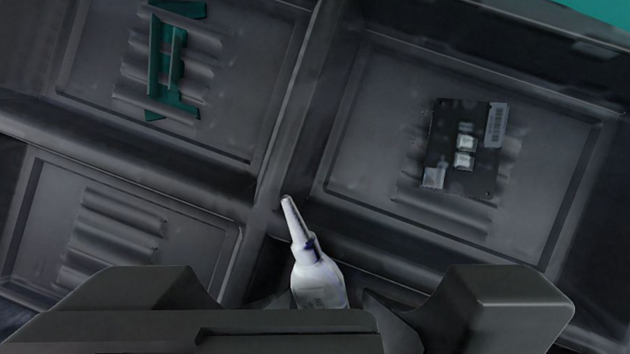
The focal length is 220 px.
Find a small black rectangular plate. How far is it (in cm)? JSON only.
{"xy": [462, 145], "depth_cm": 14.9}
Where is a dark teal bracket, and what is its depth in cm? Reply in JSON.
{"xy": [161, 94], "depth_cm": 17.4}
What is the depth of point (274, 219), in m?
0.138
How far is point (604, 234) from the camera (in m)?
0.143
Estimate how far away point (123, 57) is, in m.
0.178
